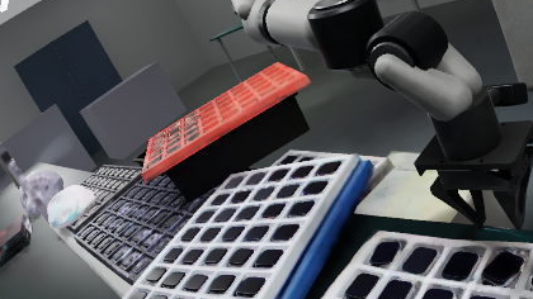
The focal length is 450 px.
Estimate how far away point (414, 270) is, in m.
0.53
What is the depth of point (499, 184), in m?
0.36
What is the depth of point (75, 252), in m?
1.28
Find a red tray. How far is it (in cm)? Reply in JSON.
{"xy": [246, 105], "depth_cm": 112.9}
